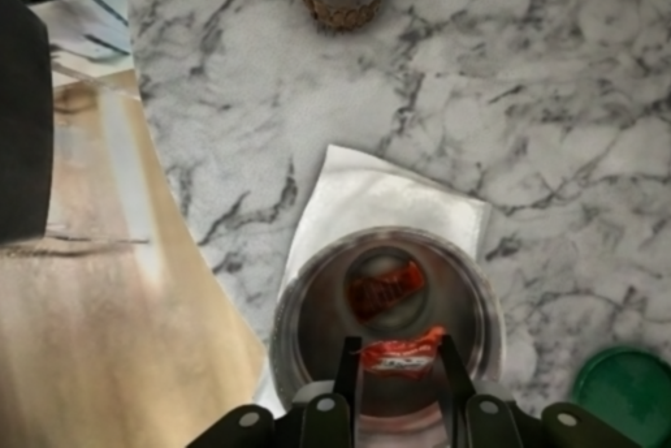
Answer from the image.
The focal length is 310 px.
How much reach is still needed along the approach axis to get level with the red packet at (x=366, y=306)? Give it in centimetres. Approximately 10.6 cm.
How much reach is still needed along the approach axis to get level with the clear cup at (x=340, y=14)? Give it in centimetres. Approximately 13.4 cm.
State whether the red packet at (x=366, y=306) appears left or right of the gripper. Left.
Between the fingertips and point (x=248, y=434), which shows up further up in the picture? The fingertips.
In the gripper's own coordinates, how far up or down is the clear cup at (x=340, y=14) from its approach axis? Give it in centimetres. Up by 20.0 cm.
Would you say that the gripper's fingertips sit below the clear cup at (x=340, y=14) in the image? Yes.
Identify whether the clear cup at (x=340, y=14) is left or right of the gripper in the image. Left.
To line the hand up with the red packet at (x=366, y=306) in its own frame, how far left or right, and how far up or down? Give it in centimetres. Left by 1.9 cm, then down by 2.3 cm.
